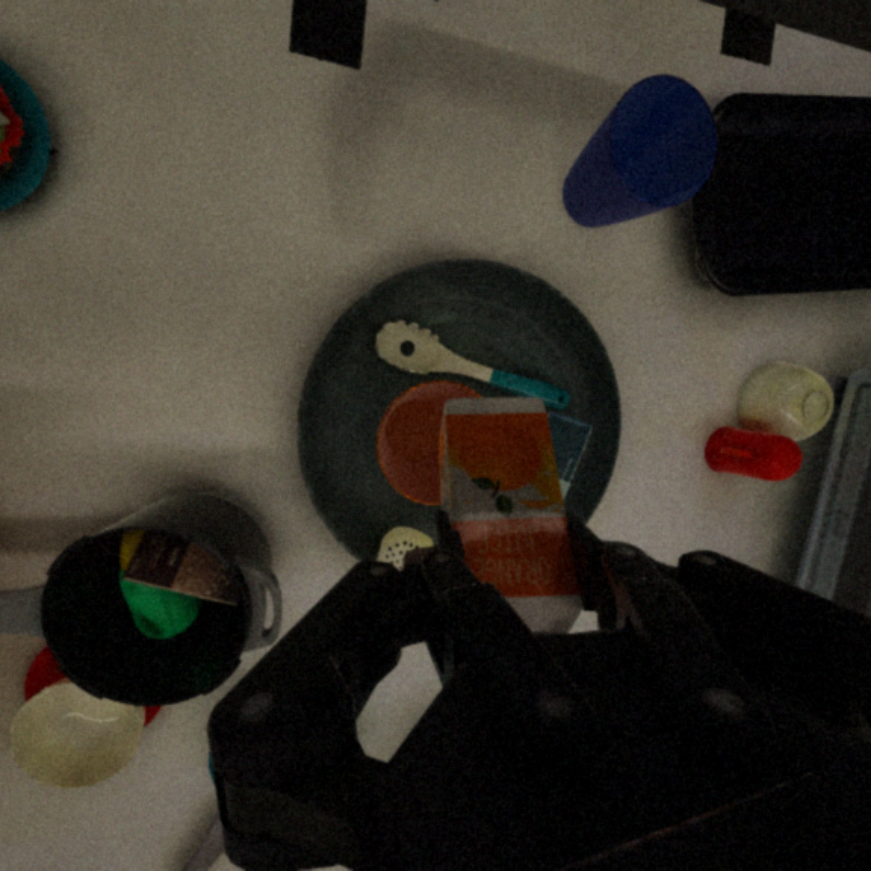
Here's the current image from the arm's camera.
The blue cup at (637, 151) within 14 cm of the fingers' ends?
no
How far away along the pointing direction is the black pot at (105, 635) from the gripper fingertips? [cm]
Looks like 8.6 cm.
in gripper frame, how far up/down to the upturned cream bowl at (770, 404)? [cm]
It's 2.3 cm up.
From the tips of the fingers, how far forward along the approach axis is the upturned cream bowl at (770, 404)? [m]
Close to 0.215 m.
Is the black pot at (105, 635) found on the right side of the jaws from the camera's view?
no
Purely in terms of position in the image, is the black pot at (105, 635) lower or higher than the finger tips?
The black pot at (105, 635) is lower in the image.
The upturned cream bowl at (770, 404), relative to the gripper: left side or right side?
Right, I think.
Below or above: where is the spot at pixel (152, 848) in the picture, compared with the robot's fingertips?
In the picture, the spot at pixel (152, 848) is below the robot's fingertips.
